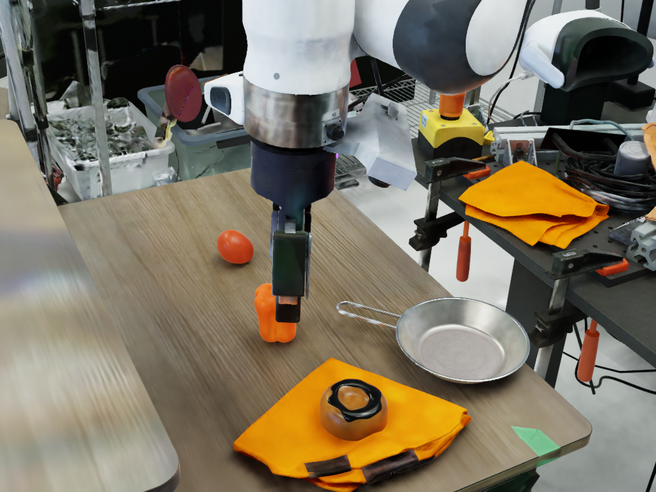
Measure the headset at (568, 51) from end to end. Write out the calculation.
Physical size ≈ 19.0 cm
Opposite edges: (519, 62), (643, 35)
Size in pixels = √((643 − 519)² + (62 − 35)²) = 127 px
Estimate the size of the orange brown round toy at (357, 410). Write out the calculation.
Physical size ≈ 6.2 cm
Opposite edges: (318, 410), (388, 410)
Size in pixels = 388 − 318 = 70 px
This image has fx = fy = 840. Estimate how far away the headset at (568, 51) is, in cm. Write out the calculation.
Depth = focal length × physical size ÷ size in pixels = 840 × 19.0 ÷ 127 = 125.7 cm
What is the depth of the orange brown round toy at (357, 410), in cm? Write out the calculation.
Depth = focal length × physical size ÷ size in pixels = 840 × 6.2 ÷ 70 = 74.4 cm
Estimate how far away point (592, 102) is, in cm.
134.5
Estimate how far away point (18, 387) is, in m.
0.62
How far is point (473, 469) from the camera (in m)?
0.74
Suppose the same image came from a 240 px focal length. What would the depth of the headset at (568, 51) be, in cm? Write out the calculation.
Depth = focal length × physical size ÷ size in pixels = 240 × 19.0 ÷ 127 = 35.9 cm
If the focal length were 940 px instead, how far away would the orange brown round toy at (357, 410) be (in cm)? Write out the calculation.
Depth = focal length × physical size ÷ size in pixels = 940 × 6.2 ÷ 70 = 83.3 cm
